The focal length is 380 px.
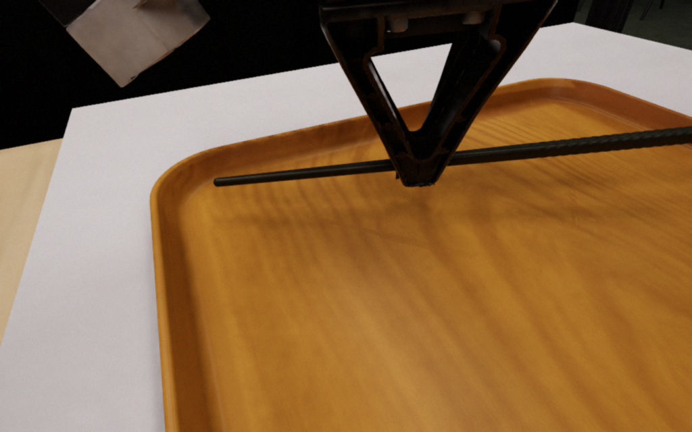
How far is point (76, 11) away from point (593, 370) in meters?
0.175

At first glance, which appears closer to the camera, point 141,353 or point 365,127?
point 141,353

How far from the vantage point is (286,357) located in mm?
111

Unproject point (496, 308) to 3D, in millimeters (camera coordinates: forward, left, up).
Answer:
(123, -48, -30)

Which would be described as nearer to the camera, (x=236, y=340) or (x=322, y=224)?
(x=236, y=340)

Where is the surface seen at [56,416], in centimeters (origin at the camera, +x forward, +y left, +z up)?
(10.3, 7.8, -5.4)

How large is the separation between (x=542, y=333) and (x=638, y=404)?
0.088ft

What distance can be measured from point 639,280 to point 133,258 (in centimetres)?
18.4

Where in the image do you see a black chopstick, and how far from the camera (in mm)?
(571, 147), 152 mm

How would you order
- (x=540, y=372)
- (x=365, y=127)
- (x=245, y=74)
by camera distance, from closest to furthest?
(x=540, y=372)
(x=365, y=127)
(x=245, y=74)

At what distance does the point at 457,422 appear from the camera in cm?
9.6

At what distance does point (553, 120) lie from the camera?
22.7 centimetres

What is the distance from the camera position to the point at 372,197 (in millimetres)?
172

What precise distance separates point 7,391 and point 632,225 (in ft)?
0.720

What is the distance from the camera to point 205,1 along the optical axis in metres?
0.888

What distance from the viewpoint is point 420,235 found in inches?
5.94

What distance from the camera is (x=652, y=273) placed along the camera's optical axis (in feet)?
0.434

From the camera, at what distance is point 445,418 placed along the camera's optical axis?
97mm
